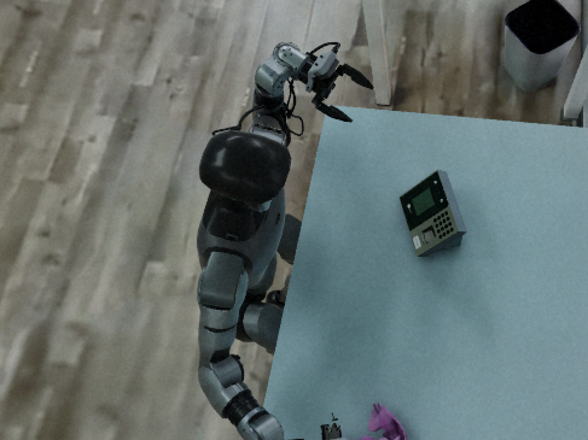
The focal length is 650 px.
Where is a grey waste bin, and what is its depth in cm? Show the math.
Position in the image: (553, 31)
Endpoints: (506, 69), (566, 9)
Apparent span = sqrt((566 - 506)**2 + (69 - 9)**2) = 85 px
Real span ~ 31.0 cm
Distance = focal length * real span / apparent span = 650 * 31.0 / 85 = 237.1 cm
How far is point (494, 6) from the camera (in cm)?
266.2
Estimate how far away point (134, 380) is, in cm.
214.1
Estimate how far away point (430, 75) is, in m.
2.547
